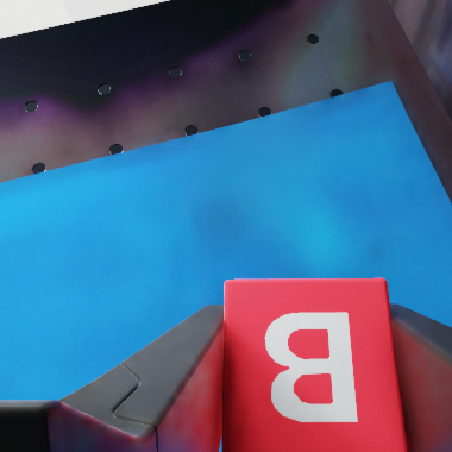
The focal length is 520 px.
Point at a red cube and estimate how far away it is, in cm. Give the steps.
Pixel: (281, 407)
Edges: (222, 369), (398, 369)
Size in pixels = 398 - 222 = 176 px
Real size ≈ 3.0 cm
Depth = focal length * real size / size in pixels = 520 * 3.0 / 176 = 8.9 cm
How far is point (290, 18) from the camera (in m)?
0.23
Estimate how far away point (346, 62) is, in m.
0.22
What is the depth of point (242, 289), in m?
0.10
